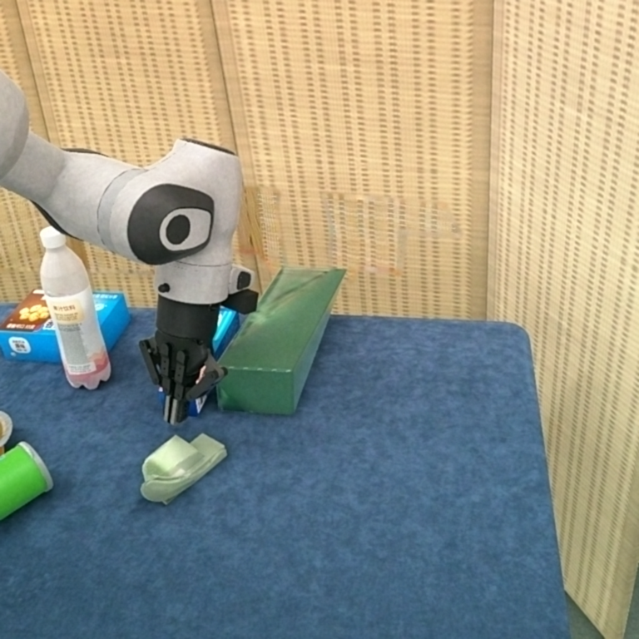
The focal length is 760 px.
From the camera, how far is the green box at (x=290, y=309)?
about 1151 mm

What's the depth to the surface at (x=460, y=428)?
about 1043 mm

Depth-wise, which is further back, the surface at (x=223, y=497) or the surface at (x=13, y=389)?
the surface at (x=13, y=389)

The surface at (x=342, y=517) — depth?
about 926 mm

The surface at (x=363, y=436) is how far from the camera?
about 1040 mm

